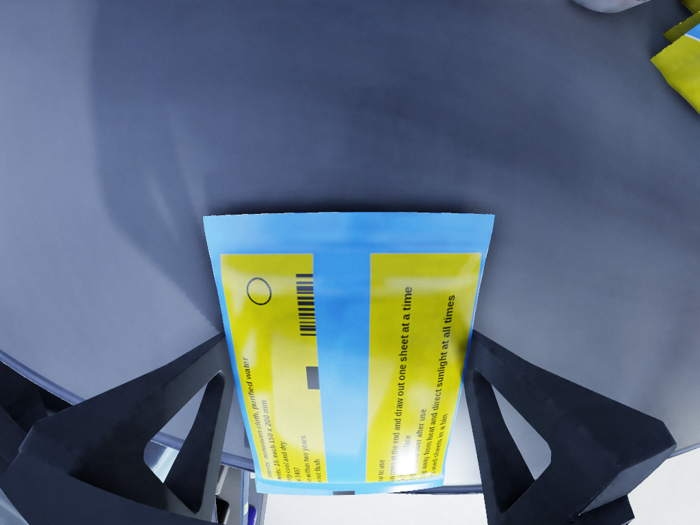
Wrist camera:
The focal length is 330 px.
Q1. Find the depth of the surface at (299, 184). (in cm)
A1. It's roughly 10.2 cm from the lens.

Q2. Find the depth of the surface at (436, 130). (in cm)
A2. It's roughly 9.7 cm from the lens.

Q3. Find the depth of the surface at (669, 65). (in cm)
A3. It's roughly 7.8 cm from the lens.

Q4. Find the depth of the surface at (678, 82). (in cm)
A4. It's roughly 8.0 cm from the lens.

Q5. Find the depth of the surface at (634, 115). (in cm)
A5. It's roughly 9.2 cm from the lens.

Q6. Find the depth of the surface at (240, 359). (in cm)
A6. It's roughly 10.3 cm from the lens.

